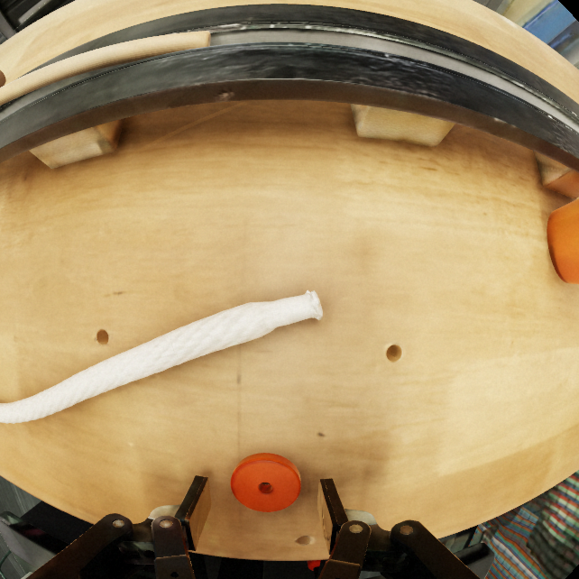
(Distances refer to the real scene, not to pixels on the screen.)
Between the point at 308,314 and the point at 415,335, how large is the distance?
63 millimetres

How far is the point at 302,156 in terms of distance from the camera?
0.469ft

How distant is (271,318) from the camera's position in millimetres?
121

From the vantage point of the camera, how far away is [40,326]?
129 millimetres

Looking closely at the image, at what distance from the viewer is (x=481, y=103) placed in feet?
0.292

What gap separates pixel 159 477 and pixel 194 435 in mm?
42

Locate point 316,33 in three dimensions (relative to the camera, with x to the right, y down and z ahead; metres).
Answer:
(0.014, -0.119, 0.092)

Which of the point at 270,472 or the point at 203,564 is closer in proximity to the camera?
the point at 270,472

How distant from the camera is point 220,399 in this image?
0.132 meters

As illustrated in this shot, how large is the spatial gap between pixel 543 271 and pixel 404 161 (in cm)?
13.4

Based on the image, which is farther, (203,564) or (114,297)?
(203,564)

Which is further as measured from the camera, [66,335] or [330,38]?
[66,335]

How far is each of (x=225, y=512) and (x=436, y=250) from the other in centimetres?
19.7

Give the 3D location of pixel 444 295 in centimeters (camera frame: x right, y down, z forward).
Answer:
(8.7, 0.3, 14.1)

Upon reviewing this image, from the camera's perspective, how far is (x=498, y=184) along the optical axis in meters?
0.149

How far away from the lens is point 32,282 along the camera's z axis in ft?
0.428

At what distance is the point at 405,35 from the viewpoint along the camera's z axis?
0.295ft
